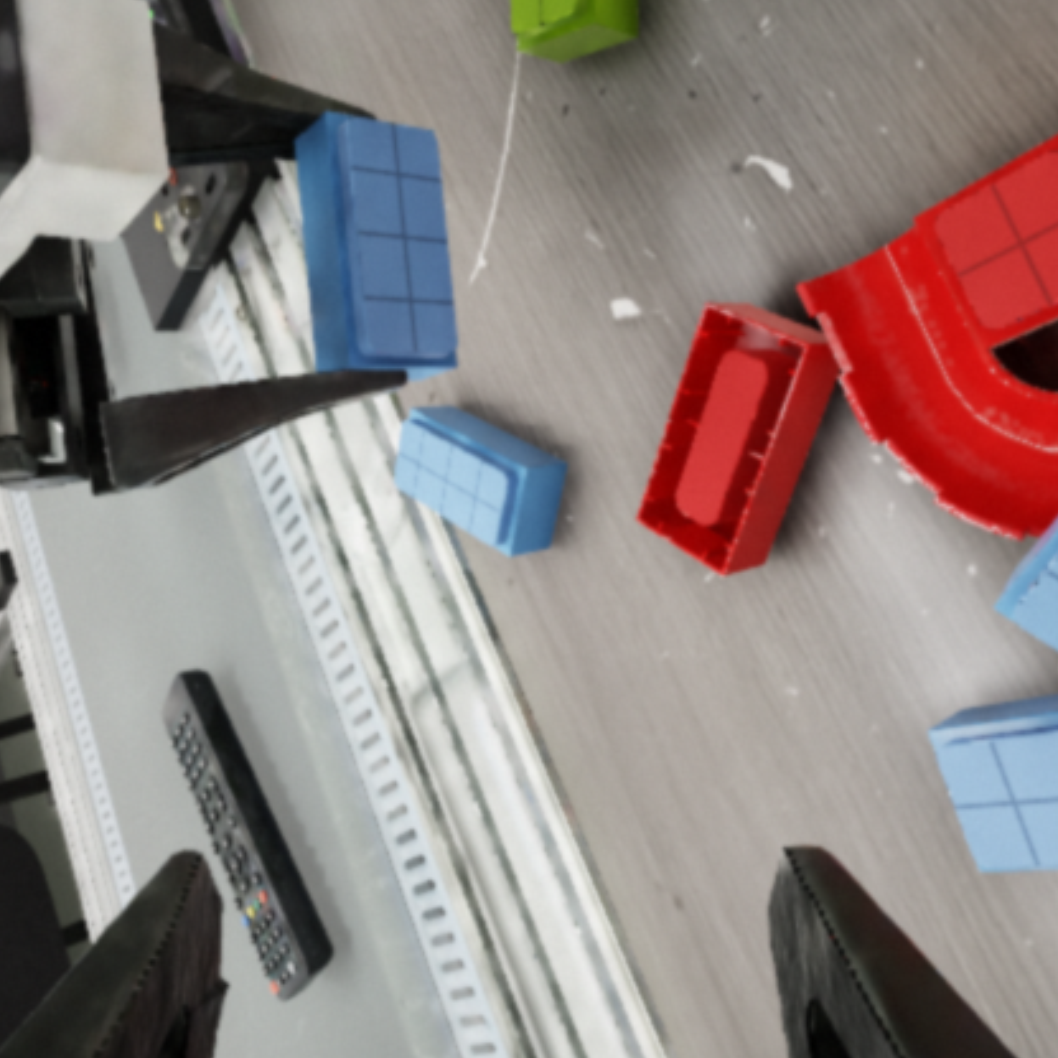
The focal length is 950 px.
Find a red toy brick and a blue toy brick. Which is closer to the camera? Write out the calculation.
Red toy brick: pixel (741, 390), depth ~ 24.0 cm
Blue toy brick: pixel (441, 474), depth ~ 33.1 cm
Comparison: 24.0 < 33.1
Closer to the camera: red toy brick
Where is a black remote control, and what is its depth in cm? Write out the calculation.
Location: (258, 835)
Endpoints: (173, 679), (308, 983)
Apparent size = sqrt((308 - 173)**2 + (983 - 679)**2) = 333 px
Actual size ~ 17.3 cm
Depth = focal length * actual size / apparent size = 950 * 17.3 / 333 = 49.4 cm
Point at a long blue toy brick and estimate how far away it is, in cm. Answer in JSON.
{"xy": [1038, 776], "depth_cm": 19.4}
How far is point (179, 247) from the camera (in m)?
0.458
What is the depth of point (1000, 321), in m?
0.190
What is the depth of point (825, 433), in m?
0.248
